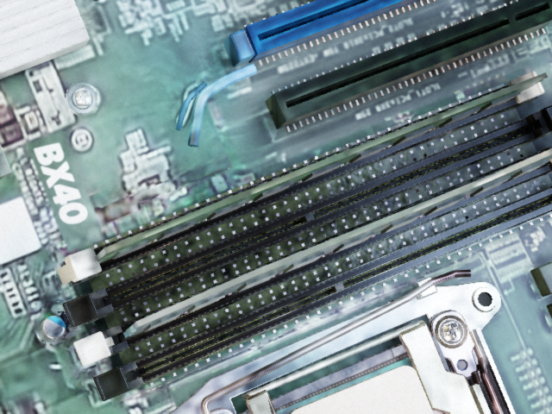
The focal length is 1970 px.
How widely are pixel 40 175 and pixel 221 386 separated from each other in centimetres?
7.6

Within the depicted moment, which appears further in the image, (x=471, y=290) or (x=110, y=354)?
(x=471, y=290)

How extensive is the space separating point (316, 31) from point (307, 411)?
0.106 m

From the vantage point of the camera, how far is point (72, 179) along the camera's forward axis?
0.539m

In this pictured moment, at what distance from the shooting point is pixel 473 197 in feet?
1.833

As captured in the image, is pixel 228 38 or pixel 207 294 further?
pixel 228 38

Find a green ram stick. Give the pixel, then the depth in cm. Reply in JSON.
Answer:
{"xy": [470, 190], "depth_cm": 53.6}

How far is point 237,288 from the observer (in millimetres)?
531

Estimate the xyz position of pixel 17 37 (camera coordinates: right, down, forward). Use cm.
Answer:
(-7.0, -4.6, 53.1)

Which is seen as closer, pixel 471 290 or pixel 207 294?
pixel 207 294

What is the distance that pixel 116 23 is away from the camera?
549mm

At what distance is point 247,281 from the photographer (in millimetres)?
521

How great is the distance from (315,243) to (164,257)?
42 mm

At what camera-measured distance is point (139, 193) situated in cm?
54.3

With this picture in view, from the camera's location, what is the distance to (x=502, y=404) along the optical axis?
0.555 metres

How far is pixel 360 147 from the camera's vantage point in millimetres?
525

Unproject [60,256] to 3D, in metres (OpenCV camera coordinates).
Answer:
(-0.058, 0.013, 0.535)

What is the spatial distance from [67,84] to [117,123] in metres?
0.017
